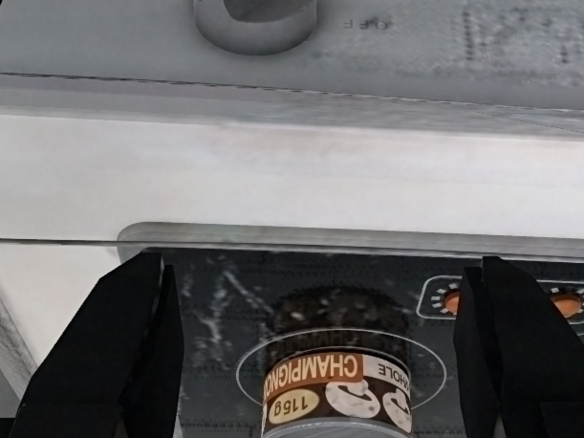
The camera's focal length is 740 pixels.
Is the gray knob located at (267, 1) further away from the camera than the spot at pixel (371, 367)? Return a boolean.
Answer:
false
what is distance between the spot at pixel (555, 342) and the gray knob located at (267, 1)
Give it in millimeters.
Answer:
157 millimeters
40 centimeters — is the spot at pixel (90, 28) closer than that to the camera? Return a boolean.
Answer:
true
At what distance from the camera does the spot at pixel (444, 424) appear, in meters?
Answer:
0.36 meters
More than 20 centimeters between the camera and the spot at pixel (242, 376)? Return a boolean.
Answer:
true
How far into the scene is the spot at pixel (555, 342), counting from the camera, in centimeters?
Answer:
11 centimeters
